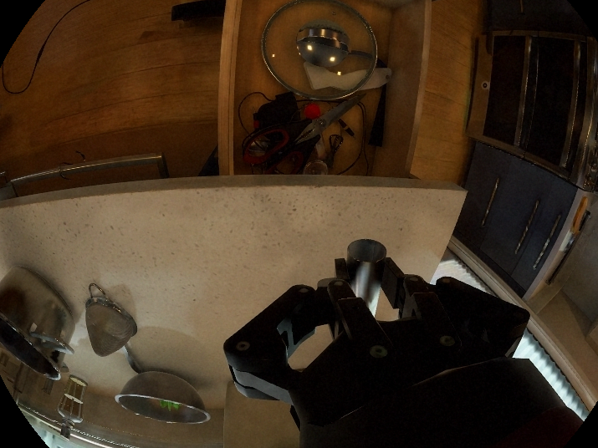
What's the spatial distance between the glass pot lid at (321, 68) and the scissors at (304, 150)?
roughly 4.9 inches
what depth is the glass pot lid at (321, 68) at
roughly 10.7 inches
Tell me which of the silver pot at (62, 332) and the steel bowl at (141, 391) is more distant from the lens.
the steel bowl
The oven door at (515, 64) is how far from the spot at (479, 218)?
roughly 39.5 inches
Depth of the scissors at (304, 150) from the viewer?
roughly 13.4 inches
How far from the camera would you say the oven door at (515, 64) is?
roughly 26.3 inches
